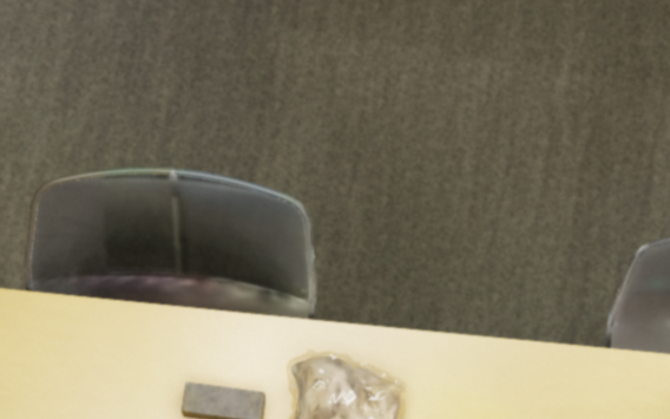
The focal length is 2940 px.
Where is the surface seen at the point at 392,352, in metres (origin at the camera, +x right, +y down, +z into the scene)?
(0.090, 0.224, 4.624)

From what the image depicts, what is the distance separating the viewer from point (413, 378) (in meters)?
4.610

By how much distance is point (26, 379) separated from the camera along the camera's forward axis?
4.610 meters

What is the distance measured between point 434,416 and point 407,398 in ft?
0.166

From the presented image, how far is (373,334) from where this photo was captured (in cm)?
463.3

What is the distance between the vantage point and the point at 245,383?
4.608 meters

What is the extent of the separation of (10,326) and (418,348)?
0.644m

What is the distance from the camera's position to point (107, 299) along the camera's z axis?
465.2cm

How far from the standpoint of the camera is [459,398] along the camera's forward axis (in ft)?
15.092

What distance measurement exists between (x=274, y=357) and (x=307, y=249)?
184 mm

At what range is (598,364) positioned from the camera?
181.80 inches

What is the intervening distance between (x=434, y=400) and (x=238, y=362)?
0.312 metres

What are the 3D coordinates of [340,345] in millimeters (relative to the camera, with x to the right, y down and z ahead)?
(8, 213, 4628)

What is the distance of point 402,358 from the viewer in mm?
4621
